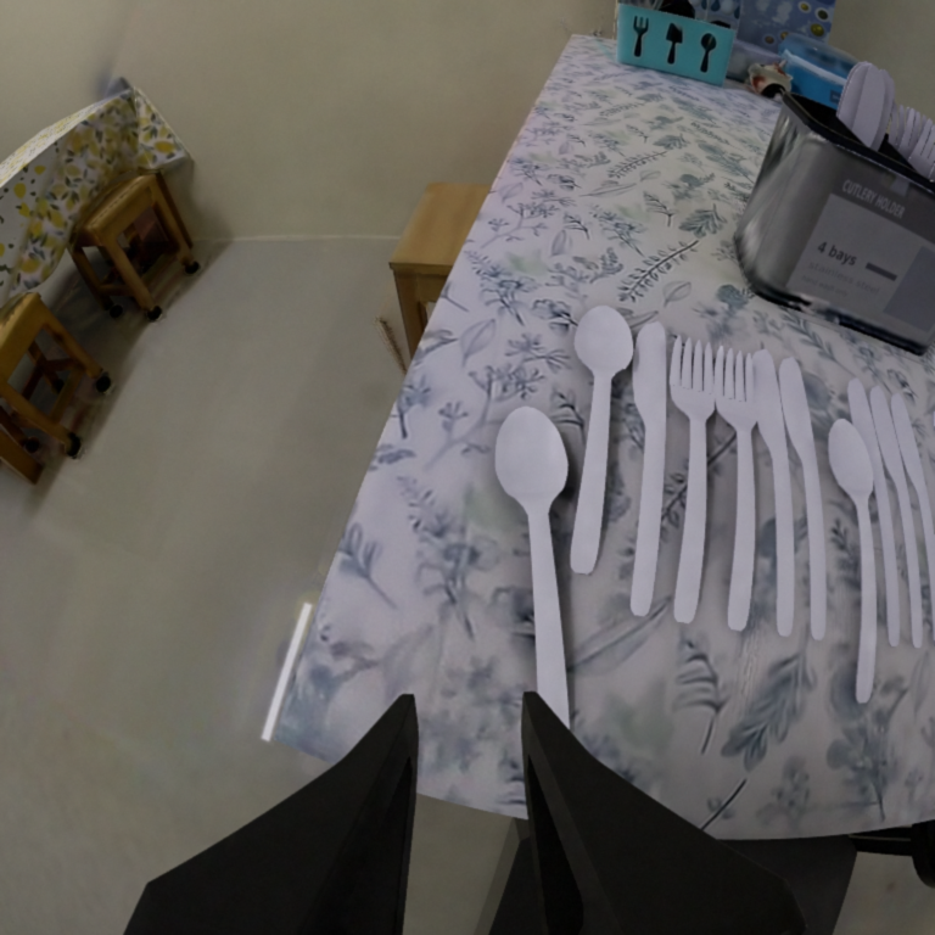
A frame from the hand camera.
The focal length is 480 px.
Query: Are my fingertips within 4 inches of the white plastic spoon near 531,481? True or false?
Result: False
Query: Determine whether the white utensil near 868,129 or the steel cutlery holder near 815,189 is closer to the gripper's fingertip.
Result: The steel cutlery holder
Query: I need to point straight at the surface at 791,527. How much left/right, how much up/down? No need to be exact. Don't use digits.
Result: Right: six inches, up: zero inches
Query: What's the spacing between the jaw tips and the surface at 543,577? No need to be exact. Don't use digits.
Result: Four inches
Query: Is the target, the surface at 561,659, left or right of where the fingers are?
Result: Right
